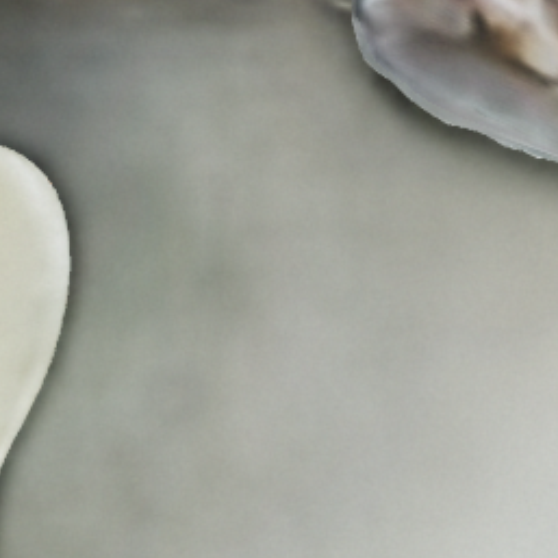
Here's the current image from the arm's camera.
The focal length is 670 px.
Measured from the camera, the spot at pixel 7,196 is 25 cm away.
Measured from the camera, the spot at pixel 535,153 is 32 cm away.
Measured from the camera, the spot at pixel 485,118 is 30 cm away.
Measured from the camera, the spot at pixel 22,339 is 24 cm away.
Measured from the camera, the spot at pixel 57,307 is 24 cm away.
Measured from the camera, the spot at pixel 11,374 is 23 cm away.
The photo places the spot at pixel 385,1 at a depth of 30 cm.
